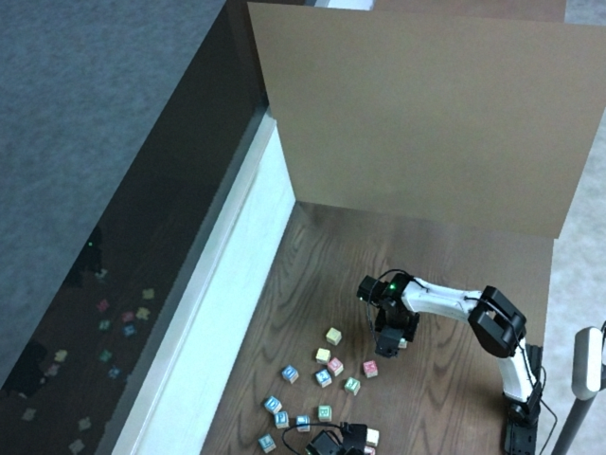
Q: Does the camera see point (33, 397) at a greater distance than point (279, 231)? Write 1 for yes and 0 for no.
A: 0
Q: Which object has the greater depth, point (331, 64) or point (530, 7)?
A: point (530, 7)
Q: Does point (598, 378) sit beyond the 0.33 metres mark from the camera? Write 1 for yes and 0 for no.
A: 1
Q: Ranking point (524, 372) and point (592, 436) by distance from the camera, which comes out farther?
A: point (592, 436)
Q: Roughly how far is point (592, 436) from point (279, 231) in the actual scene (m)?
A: about 1.34 metres
